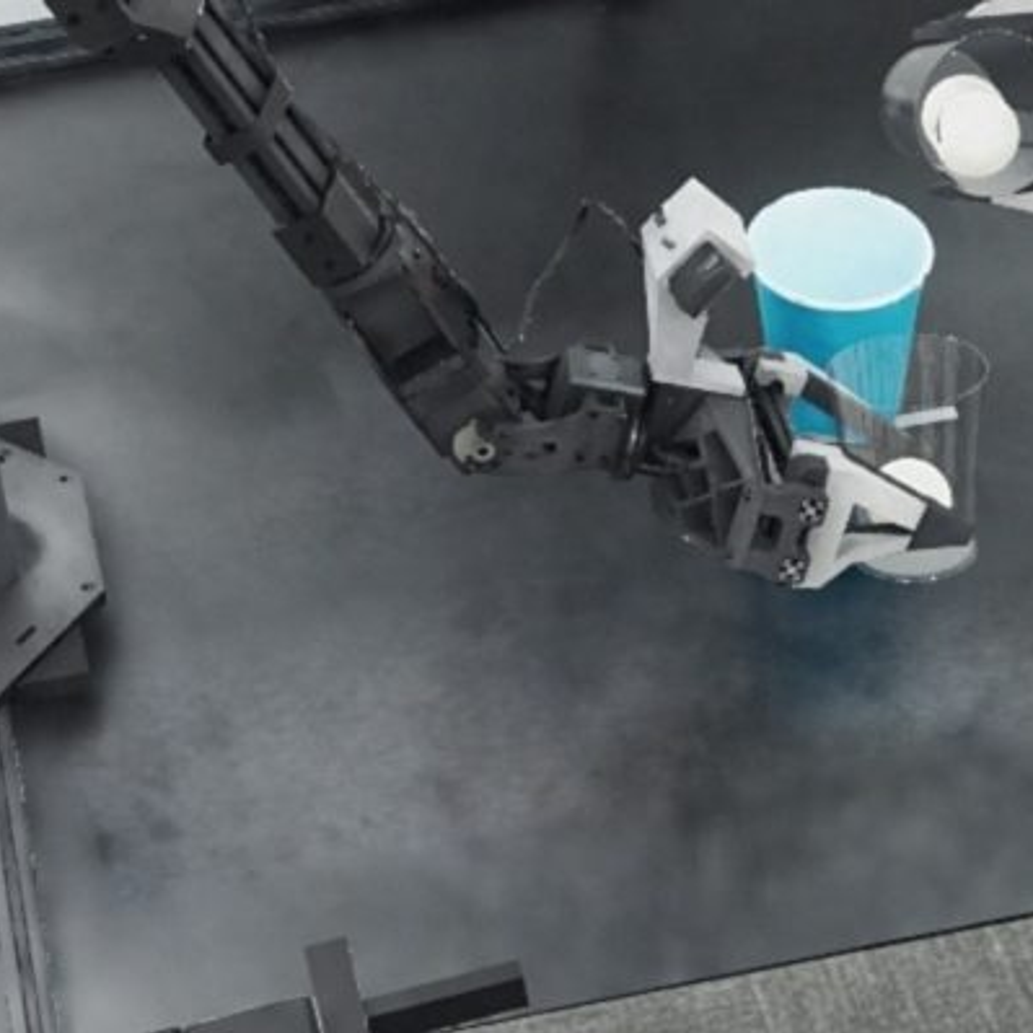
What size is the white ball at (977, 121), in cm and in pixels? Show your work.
True size ≈ 3.9 cm
Opposite edges: (977, 91), (977, 175)
Apparent size = 175 - 91 = 84 px
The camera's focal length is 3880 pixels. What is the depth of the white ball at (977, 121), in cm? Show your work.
Depth = focal length * true size / apparent size = 3880 * 3.9 / 84 = 180.1 cm
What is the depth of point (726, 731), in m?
1.80
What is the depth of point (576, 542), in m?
1.89
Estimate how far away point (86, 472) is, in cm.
193.8
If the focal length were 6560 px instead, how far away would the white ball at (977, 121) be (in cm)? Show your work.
Depth = focal length * true size / apparent size = 6560 * 3.9 / 84 = 304.6 cm
